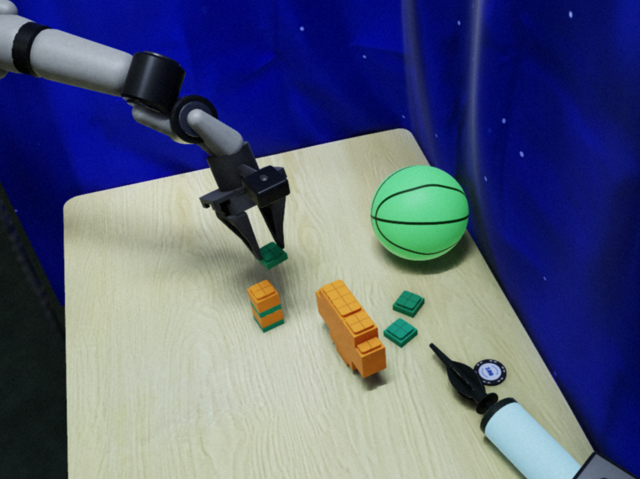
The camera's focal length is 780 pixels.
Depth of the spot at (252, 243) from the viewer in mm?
982

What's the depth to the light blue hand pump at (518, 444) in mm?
827

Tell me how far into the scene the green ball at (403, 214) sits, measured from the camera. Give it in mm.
1038

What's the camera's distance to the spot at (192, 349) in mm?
1039

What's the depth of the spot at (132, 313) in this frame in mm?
1104

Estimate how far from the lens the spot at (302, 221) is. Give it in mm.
1219

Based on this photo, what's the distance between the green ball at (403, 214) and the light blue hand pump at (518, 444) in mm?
343

